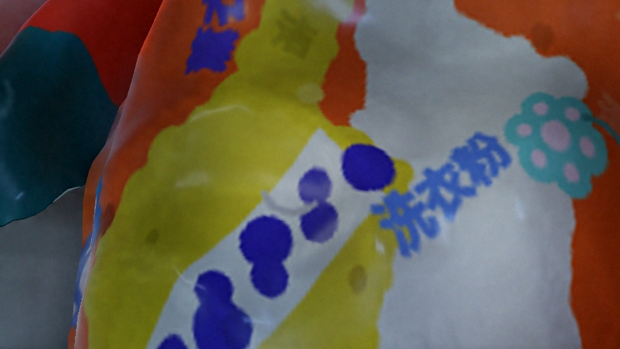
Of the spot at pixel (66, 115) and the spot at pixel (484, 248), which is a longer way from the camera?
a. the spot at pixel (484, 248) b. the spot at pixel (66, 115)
b.
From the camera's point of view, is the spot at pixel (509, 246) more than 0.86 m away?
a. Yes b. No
b.
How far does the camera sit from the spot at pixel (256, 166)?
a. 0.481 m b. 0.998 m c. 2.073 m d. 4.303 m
a.
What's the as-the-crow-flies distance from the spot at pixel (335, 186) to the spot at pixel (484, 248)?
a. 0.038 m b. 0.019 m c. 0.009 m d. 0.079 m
a.
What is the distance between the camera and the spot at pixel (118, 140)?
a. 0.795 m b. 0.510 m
b.
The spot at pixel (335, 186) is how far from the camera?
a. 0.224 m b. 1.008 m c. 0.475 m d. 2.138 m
c.
